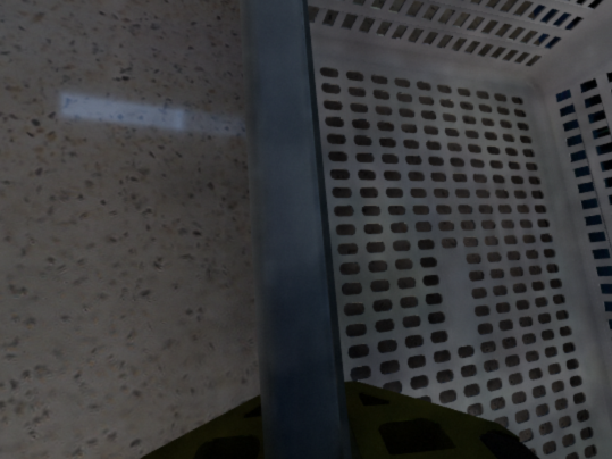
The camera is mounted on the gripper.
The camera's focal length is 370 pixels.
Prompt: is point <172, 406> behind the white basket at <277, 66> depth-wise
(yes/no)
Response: yes

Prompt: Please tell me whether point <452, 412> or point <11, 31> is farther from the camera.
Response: point <11, 31>

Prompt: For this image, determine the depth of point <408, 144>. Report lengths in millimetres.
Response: 232

